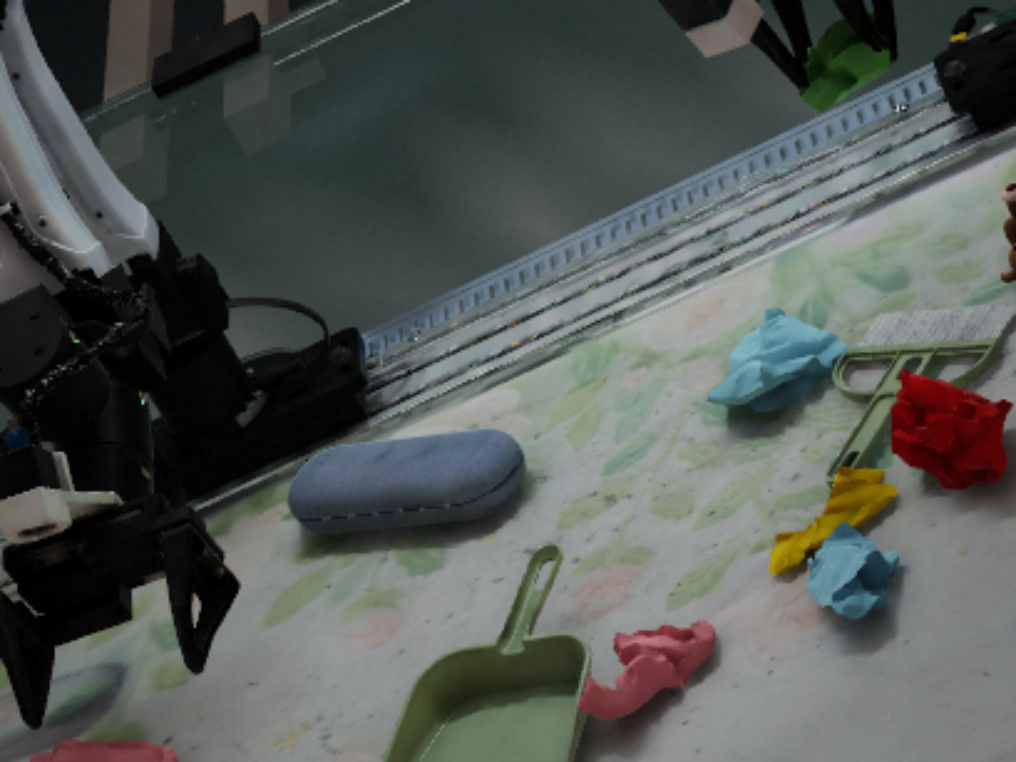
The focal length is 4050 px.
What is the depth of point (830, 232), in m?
2.503
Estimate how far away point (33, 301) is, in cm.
229.6
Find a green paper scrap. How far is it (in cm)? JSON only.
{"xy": [855, 65], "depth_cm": 218.0}
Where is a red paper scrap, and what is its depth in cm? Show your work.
Position in the image: (960, 435)
Endpoints: (935, 475), (964, 390)
Size in pixels = sqrt((964 - 935)^2 + (475 - 390)^2) = 90 px
Real size: about 4.9 cm
Depth = focal length * real size / size in pixels = 4050 * 4.9 / 90 = 220.5 cm
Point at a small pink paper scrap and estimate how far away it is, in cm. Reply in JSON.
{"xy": [674, 646], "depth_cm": 217.1}
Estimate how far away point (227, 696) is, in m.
2.372
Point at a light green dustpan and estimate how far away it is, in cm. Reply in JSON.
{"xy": [525, 711], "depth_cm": 221.1}
